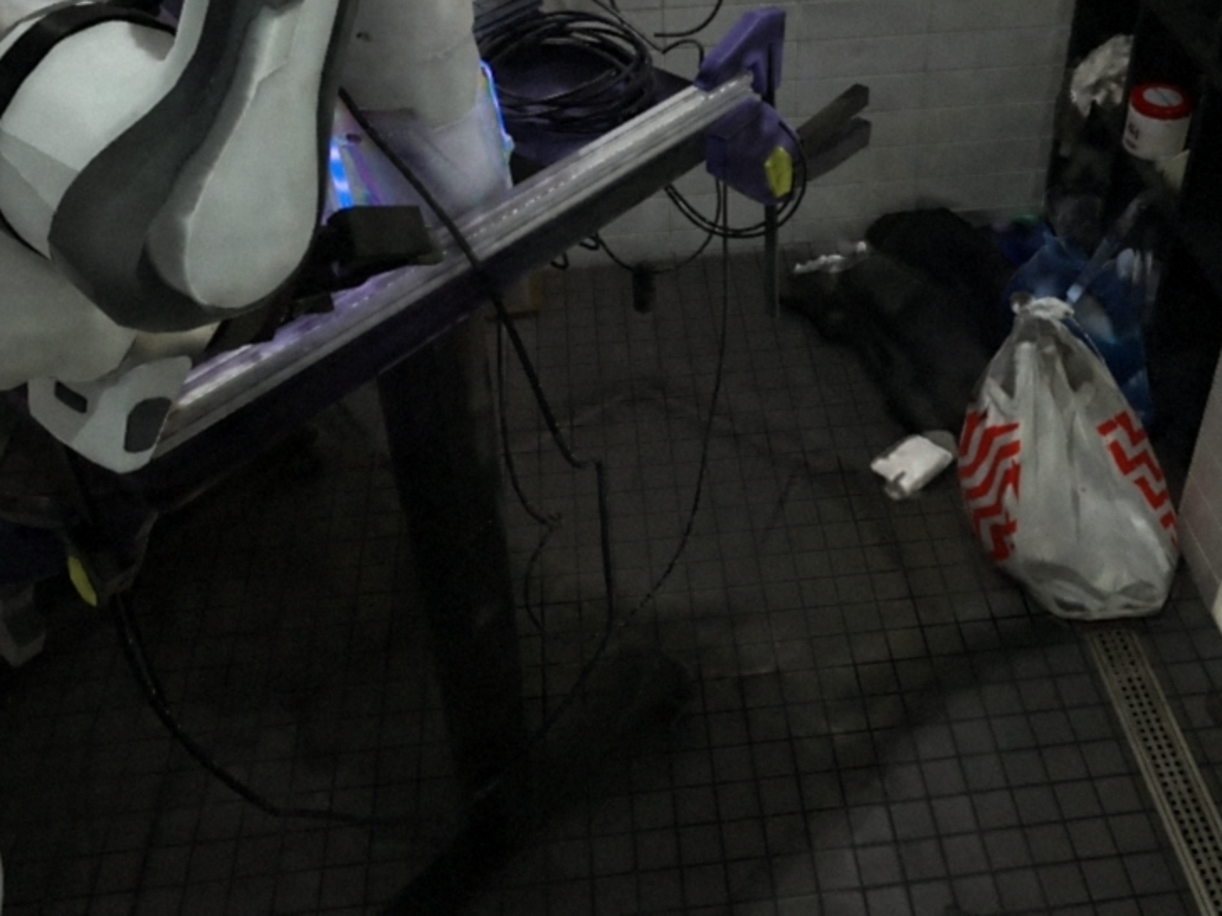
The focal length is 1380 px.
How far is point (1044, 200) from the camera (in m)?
2.587
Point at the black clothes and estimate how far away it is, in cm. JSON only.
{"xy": [938, 385], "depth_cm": 219.5}
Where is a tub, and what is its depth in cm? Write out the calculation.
Position in the image: (1160, 130)
Edges: (1147, 159), (1166, 84)
Size in the image = √((1166 - 1147)² + (159 - 84)²) = 77 px
True size ≈ 12.3 cm
Depth = focal length × true size / size in the image = 1380 × 12.3 / 77 = 220.4 cm
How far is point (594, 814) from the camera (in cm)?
164.4
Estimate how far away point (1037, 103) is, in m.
2.505
